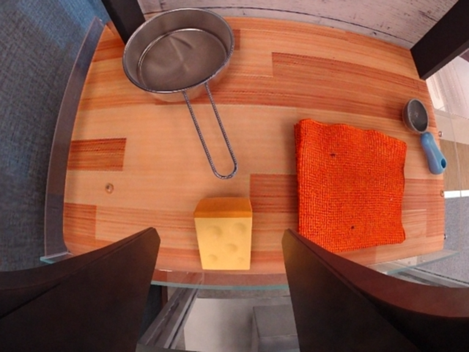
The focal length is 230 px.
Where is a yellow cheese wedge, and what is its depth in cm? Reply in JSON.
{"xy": [227, 218], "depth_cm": 14.6}
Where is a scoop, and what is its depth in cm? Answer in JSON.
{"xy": [412, 119], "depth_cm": 18.9}
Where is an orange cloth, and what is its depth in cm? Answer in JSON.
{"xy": [346, 215], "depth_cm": 17.2}
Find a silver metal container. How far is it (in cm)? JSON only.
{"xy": [154, 56], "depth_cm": 19.7}
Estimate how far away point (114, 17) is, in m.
0.14
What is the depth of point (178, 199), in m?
0.18
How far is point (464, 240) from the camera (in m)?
0.71
